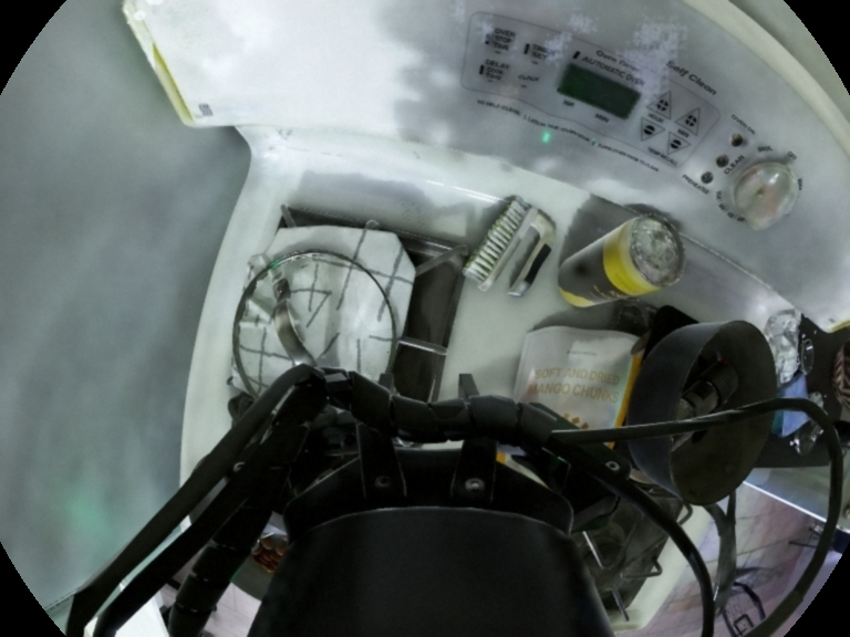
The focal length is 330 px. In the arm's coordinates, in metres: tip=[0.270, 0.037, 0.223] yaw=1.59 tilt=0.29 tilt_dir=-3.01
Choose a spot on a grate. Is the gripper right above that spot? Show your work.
Grate: at (607, 587)
Spot straight below the gripper: (430, 365)
Offset right in the picture ≈ 0.224 m
Offset up in the picture ≈ -0.293 m
Picture right, in the arm's axes = (cos(yaw), sin(yaw)) = (cos(1.59), sin(1.59)) = (-0.019, 1.000)
Picture up, in the arm's axes = (-sin(yaw), cos(yaw)) = (-1.000, -0.019)
Move = offset right × picture right + offset up × picture up = 0.224 × (-0.019, 1.000) + (-0.293) × (-1.000, -0.019) = (0.289, 0.230) m
Goal = tip + move = (0.270, 0.037) + (0.289, 0.230) = (0.559, 0.267) m
Distance to move = √(0.289² + 0.230²) = 0.369 m
Lined up (within 0.02 m)? 0.369 ≥ 0.02, so no
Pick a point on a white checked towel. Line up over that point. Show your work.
White checked towel: at (394, 273)
Spot straight below the gripper: (430, 365)
Offset right in the picture ≈ -0.031 m
Offset up in the picture ≈ 0.086 m
Picture right, in the arm's axes = (cos(yaw), sin(yaw)) = (cos(1.59), sin(1.59)) = (-0.019, 1.000)
Picture up, in the arm's axes = (-sin(yaw), cos(yaw)) = (-1.000, -0.019)
Move = offset right × picture right + offset up × picture up = -0.031 × (-0.019, 1.000) + 0.086 × (-1.000, -0.019) = (-0.085, -0.033) m
Goal = tip + move = (0.270, 0.037) + (-0.085, -0.033) = (0.185, 0.004) m
Distance to move = √((-0.085)² + (-0.033)²) = 0.091 m
Lined up already (within 0.02 m)? 0.091 ≥ 0.02, so no
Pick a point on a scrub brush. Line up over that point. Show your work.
Scrub brush: at (494, 249)
Spot straight below the gripper: (430, 365)
Offset right in the picture ≈ 0.061 m
Offset up in the picture ≈ 0.113 m
Picture right, in the arm's axes = (cos(yaw), sin(yaw)) = (cos(1.59), sin(1.59)) = (-0.019, 1.000)
Picture up, in the arm's axes = (-sin(yaw), cos(yaw)) = (-1.000, -0.019)
Move = offset right × picture right + offset up × picture up = 0.061 × (-0.019, 1.000) + 0.113 × (-1.000, -0.019) = (-0.114, 0.059) m
Goal = tip + move = (0.270, 0.037) + (-0.114, 0.059) = (0.156, 0.096) m
Distance to move = √((-0.114)² + 0.059²) = 0.128 m
Lined up already (within 0.02 m)? 0.128 ≥ 0.02, so no
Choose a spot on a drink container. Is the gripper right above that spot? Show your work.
Drink container: at (629, 263)
Spot straight below the gripper: (430, 365)
Offset right in the picture ≈ 0.137 m
Offset up in the picture ≈ 0.077 m
Picture right, in the arm's axes = (cos(yaw), sin(yaw)) = (cos(1.59), sin(1.59)) = (-0.019, 1.000)
Picture up, in the arm's axes = (-sin(yaw), cos(yaw)) = (-1.000, -0.019)
Move = offset right × picture right + offset up × picture up = 0.137 × (-0.019, 1.000) + 0.077 × (-1.000, -0.019) = (-0.080, 0.136) m
Goal = tip + move = (0.270, 0.037) + (-0.080, 0.136) = (0.190, 0.173) m
Distance to move = √((-0.080)² + 0.136²) = 0.158 m
Lined up (within 0.02 m)? 0.158 ≥ 0.02, so no
